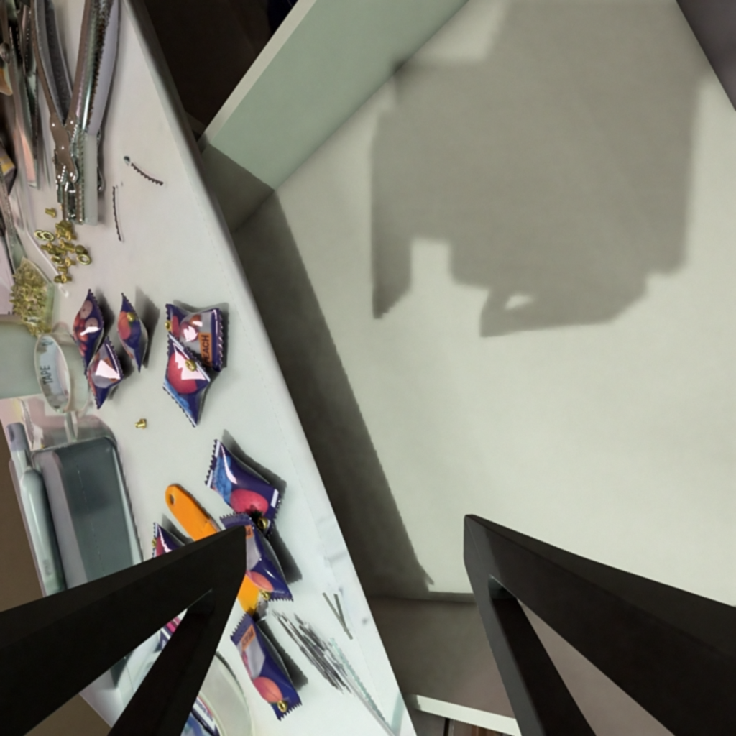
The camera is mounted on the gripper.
The spot at <436, 47> is how far from the camera?
A) 0.052 metres
B) 0.169 metres
C) 0.306 metres
D) 0.093 metres
B
How much distance separates the camera from the grey box @ <91, 458>?
A) 0.400 metres
B) 0.222 metres
B
Depth difference? the tape roll @ <75, 366> vs. the candy packet @ <202, 340>.
A) 0.090 metres
B) 0.062 metres
A
i need the depth for the orange scraper @ <187, 514>
A) 0.133 metres
B) 0.193 metres
B
